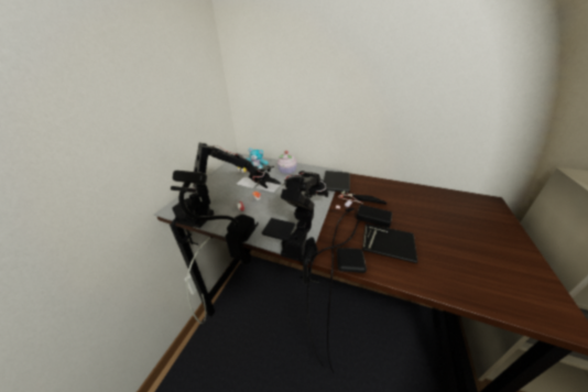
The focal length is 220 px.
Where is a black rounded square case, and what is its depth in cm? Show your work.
Location: (348, 264)
Endpoints: (336, 260), (364, 260)
Size in the image = 364 − 336 = 28 px
Real size ≈ 7.4 cm
Depth = focal length × real size / size in the image = 220 × 7.4 / 28 = 58.1 cm
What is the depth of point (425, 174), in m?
0.939
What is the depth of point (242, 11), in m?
0.899
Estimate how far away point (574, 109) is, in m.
0.676
